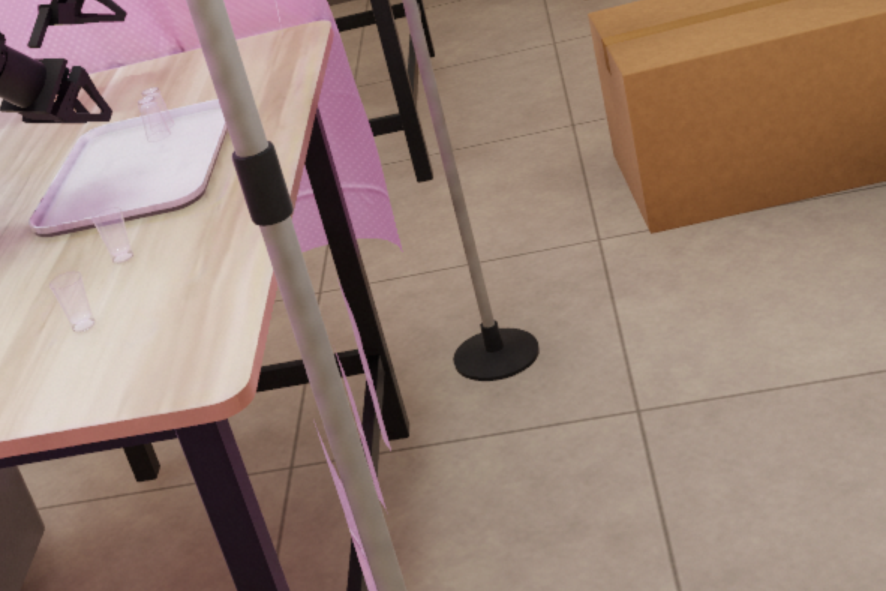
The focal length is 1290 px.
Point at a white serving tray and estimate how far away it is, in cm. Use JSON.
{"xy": [123, 159], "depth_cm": 167.6}
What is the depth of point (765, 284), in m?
2.358
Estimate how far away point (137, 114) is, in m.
1.829
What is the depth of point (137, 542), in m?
2.183
